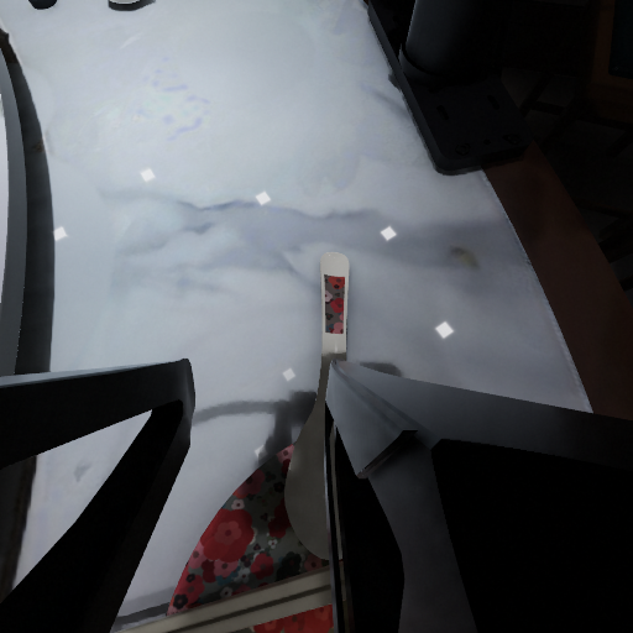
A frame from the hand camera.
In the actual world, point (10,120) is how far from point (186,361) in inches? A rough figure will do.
About 11 inches
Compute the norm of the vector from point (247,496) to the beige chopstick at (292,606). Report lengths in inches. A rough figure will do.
About 2 inches
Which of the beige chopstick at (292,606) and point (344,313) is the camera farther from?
Point (344,313)
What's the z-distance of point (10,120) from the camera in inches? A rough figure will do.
About 8 inches
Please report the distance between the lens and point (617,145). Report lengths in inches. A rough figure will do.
About 42 inches
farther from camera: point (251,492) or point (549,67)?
Point (549,67)
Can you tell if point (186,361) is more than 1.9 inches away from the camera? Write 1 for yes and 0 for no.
1
